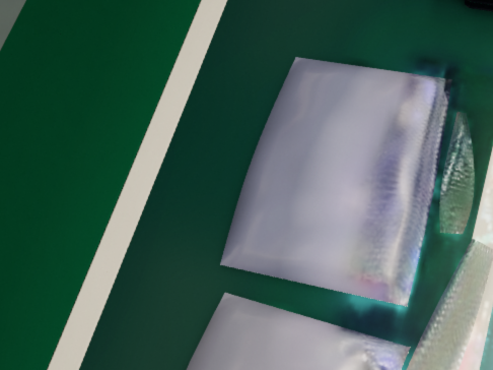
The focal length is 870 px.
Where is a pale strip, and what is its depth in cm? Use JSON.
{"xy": [449, 321], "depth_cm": 112.5}
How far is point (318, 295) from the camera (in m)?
1.165
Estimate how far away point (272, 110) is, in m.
1.297
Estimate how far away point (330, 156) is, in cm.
122.5
